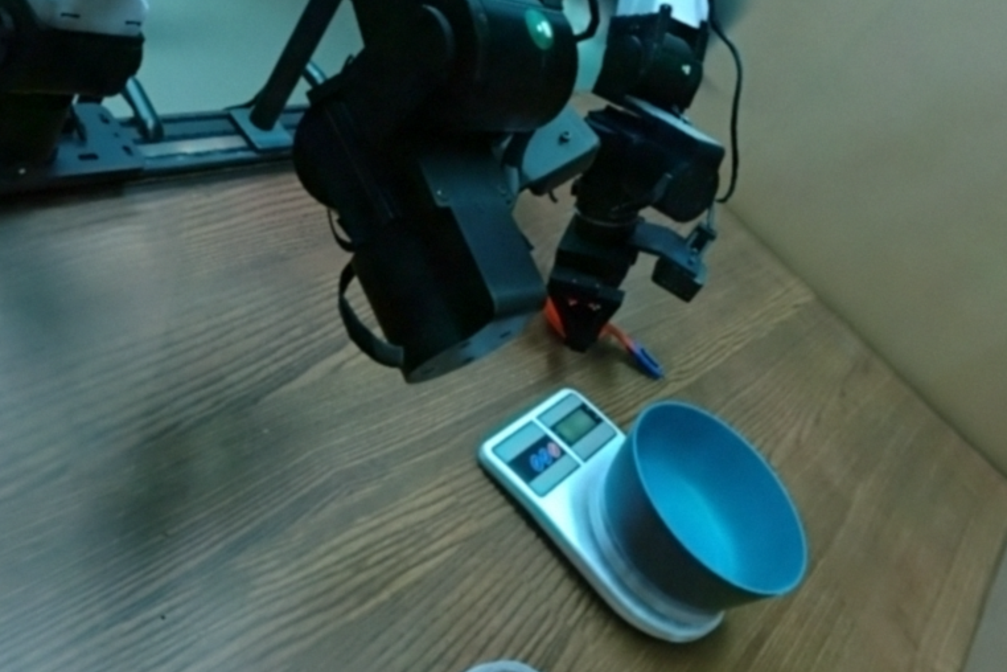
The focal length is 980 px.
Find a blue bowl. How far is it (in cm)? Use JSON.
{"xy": [660, 486], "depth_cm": 81.7}
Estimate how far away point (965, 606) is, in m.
1.048
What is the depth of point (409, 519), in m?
0.699
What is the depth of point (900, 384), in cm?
135.3
